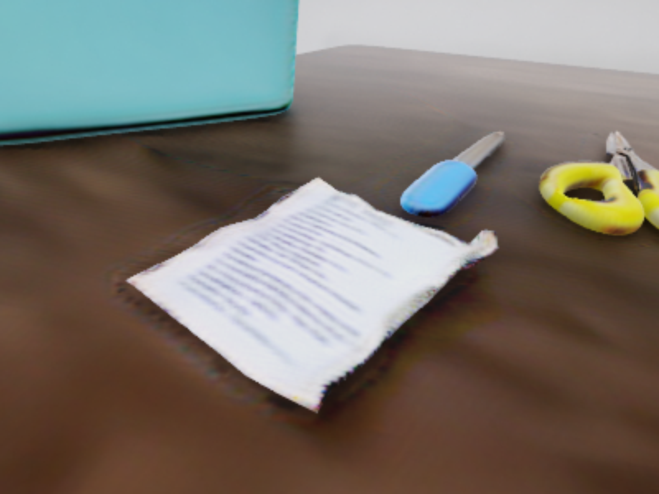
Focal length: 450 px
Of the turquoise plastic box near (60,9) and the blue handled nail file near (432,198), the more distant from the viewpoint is the turquoise plastic box.
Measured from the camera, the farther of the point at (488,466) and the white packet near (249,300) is the white packet near (249,300).
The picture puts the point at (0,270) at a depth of 3.5 inches.
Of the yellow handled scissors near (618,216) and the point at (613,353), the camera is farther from the yellow handled scissors near (618,216).
